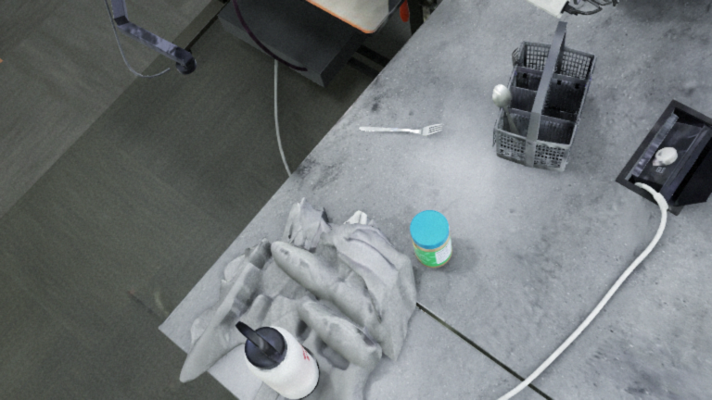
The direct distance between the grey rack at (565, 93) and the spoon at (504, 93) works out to 17 cm.
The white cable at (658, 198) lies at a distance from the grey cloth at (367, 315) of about 61 cm.
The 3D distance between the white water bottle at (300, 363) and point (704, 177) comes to 85 cm.
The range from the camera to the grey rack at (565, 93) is 156 cm.
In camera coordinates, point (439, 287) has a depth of 149 cm.
